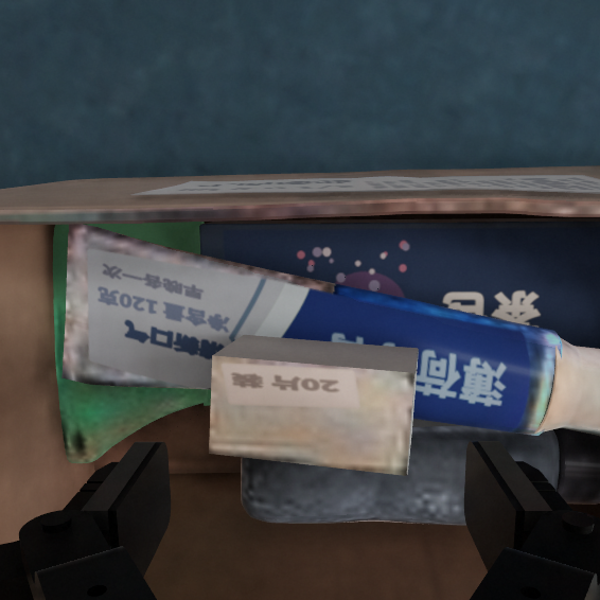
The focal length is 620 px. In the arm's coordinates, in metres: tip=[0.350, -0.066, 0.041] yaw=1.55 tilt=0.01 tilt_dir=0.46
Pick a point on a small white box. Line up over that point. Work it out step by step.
Small white box: pixel (294, 410)
Spot straight below the gripper: (317, 427)
Offset right in the image ≈ -0.007 m
Offset up in the image ≈ 0.005 m
Image right, in the arm's axes = (cos(yaw), sin(yaw)) = (cos(1.55), sin(1.55)) = (0.021, 1.000)
Image up, in the arm's axes = (-sin(yaw), cos(yaw)) = (-1.000, 0.021)
Move = offset right × image right + offset up × image up = -0.007 × (0.021, 1.000) + 0.005 × (-1.000, 0.021) = (-0.005, -0.007) m
Target = tip + move = (0.350, -0.066) + (-0.005, -0.007) = (0.345, -0.073) m
Distance to move = √((-0.005)² + (-0.007)²) = 0.009 m
Lined up already (within 0.02 m)? 0.009 < 0.02, so yes
